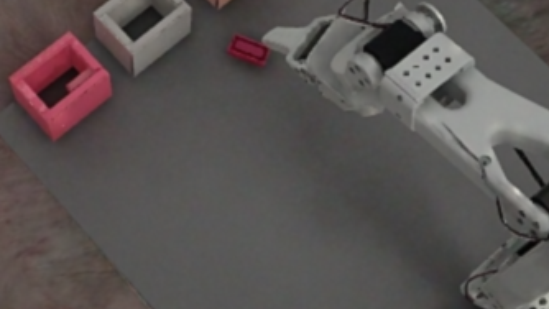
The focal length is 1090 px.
Query: Where along the depth axis is the small red brick at (258, 55), counting from the camera in millimeters? Leave out the unit.
Result: 894
Query: Looking at this photo, what's the depth of the pink box at (78, 99) in millimeters? Leave out the unit.
Result: 831
Query: Has the white box at (160, 38) got more than 1000 millimetres of space between it and the camera?
Result: No
